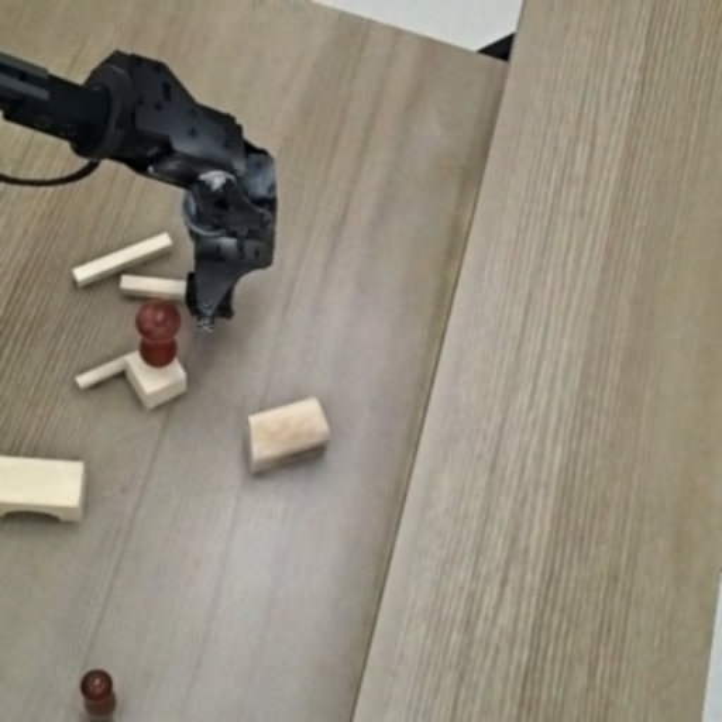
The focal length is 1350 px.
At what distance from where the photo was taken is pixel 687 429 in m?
0.781

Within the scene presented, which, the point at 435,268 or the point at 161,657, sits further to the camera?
the point at 435,268

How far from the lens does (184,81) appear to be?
0.991 meters

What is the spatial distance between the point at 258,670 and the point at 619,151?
394 mm

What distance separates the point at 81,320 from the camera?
902 mm

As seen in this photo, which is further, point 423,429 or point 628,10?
point 628,10

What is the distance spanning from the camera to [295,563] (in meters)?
0.855

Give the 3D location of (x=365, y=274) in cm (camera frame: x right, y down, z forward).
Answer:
(0.3, -6.1, 94.6)

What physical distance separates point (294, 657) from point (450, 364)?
0.209m

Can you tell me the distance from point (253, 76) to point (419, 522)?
41.4cm

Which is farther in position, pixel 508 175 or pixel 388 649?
pixel 508 175

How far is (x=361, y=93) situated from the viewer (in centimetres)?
100.7

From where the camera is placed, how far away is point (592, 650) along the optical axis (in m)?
0.720

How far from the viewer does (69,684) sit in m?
0.806

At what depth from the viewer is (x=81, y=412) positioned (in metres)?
0.876

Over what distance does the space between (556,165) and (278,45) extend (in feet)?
0.907

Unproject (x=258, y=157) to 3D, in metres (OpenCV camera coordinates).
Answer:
(-0.059, -0.118, 0.786)

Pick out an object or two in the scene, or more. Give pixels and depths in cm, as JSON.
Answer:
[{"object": "wooden block", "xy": [20, 487], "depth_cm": 82.0}, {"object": "small wooden rod", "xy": [93, 375], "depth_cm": 87.8}, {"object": "wooden cube", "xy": [162, 387], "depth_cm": 86.1}]
